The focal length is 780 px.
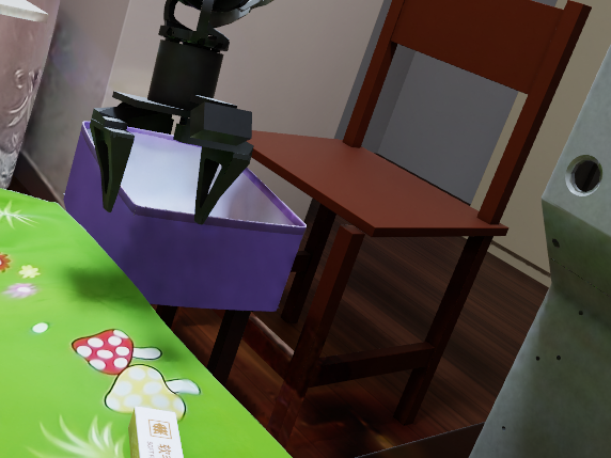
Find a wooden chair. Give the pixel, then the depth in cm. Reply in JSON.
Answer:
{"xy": [397, 202], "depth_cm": 163.4}

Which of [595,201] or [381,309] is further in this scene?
[381,309]

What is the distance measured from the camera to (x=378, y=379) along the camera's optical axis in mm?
2039

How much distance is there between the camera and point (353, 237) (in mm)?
1420

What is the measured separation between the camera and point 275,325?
211.4 cm

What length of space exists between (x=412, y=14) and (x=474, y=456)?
1292 mm

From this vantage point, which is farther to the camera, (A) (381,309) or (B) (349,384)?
(A) (381,309)

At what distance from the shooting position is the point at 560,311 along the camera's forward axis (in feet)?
2.331

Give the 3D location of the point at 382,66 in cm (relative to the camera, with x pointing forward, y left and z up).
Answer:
(191.6, -18.8, 39.8)

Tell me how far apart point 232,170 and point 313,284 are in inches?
70.26

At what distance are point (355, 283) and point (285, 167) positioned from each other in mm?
1043

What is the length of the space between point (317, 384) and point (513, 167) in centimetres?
60.3

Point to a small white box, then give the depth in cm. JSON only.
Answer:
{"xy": [160, 436], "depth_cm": 51.6}

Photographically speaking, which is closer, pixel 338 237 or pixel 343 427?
pixel 338 237

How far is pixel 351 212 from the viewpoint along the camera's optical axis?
1.462 meters

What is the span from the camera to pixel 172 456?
50.2 cm

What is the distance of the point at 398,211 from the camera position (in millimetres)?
1570

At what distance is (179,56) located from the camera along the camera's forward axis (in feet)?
2.092

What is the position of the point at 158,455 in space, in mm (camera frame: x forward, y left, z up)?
(498, 94, -144)
